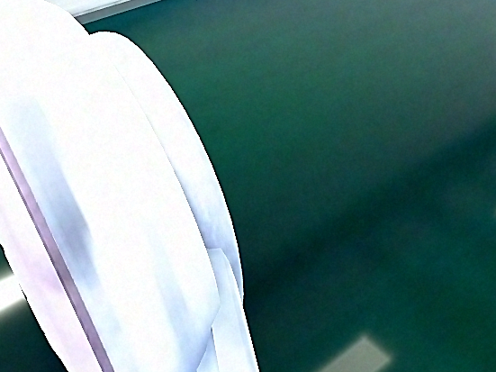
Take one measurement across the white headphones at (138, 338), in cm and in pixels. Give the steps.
Real span ≈ 3.2 cm
Edge pixels: (68, 371), (242, 290)
Apparent span = sqrt((242 - 68)^2 + (371 - 290)^2) = 192 px
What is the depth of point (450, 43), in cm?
28.8
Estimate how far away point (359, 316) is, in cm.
16.6
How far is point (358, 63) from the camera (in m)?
0.273
